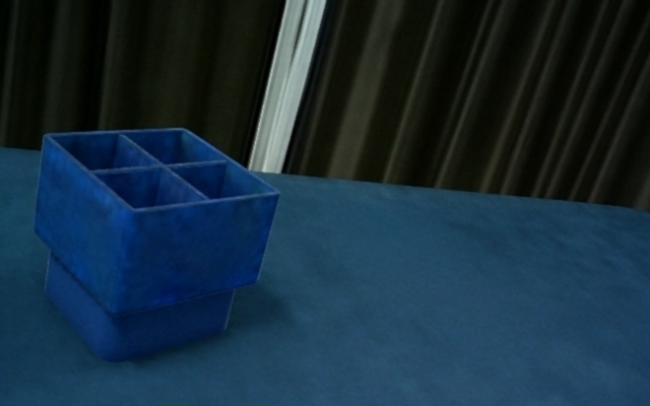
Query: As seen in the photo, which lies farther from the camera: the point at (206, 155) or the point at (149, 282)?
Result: point at (206, 155)
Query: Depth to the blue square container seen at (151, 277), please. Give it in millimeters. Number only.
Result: 247
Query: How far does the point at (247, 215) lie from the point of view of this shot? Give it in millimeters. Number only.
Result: 265
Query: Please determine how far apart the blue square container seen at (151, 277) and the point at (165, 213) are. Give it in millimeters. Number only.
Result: 24
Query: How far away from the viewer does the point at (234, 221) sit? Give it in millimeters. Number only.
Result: 262
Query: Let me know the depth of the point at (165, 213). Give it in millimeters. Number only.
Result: 238
